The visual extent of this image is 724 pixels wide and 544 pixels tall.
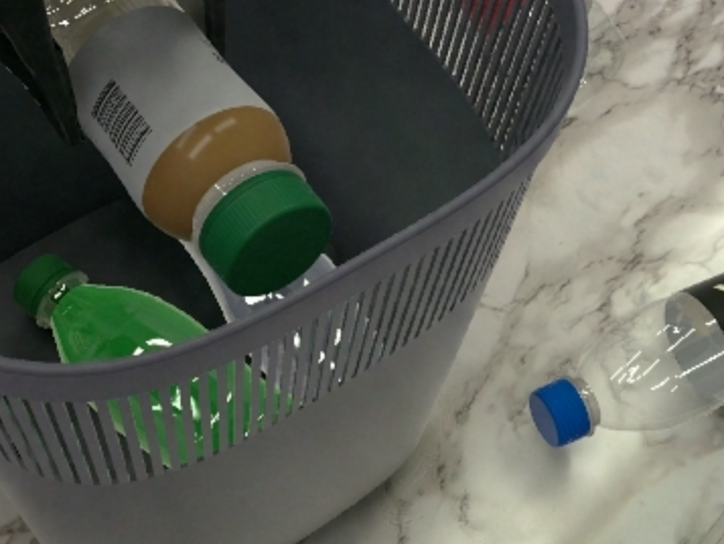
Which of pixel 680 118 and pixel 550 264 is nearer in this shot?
pixel 550 264

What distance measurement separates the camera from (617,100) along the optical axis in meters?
0.810

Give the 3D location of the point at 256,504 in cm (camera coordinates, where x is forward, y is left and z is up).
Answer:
(57.0, 4.2, -9.2)

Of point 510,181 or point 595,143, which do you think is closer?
point 510,181

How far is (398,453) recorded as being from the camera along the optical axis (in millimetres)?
662

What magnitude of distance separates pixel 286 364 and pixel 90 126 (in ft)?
0.346

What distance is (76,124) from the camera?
48.4 centimetres

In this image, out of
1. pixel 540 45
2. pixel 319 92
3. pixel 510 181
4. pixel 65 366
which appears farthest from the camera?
pixel 319 92

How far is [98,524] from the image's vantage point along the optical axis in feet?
1.713

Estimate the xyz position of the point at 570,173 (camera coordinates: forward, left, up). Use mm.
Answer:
(785, -114, 54)

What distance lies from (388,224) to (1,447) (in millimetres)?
258

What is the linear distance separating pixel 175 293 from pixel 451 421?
15.3 cm

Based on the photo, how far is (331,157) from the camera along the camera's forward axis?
0.699 meters

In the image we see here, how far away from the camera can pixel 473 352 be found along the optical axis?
729 mm

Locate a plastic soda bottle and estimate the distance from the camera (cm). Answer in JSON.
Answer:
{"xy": [664, 352], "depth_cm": 66.9}

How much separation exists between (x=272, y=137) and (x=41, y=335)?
29.6 cm

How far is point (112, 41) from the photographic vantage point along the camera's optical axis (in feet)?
1.547

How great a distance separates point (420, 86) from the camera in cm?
59.2
